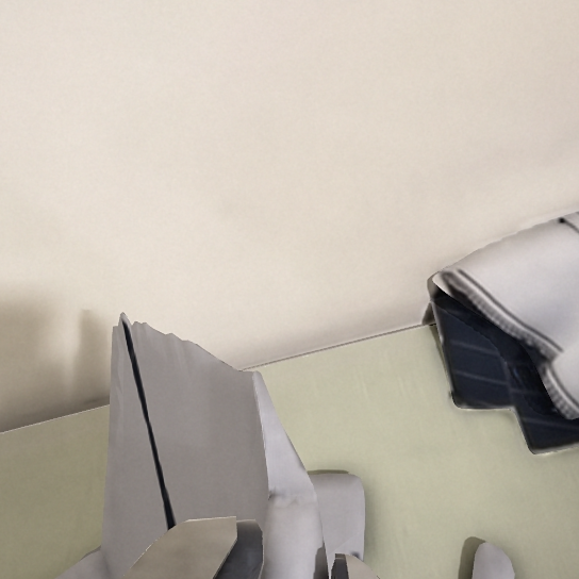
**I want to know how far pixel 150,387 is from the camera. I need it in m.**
Approx. 0.213 m

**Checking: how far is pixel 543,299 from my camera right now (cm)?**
Approx. 37.1 cm

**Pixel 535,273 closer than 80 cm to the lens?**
Yes

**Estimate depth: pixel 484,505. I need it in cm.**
Approx. 35.3 cm

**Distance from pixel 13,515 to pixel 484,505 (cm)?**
Approx. 23.1 cm

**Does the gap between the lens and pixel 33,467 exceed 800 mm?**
No

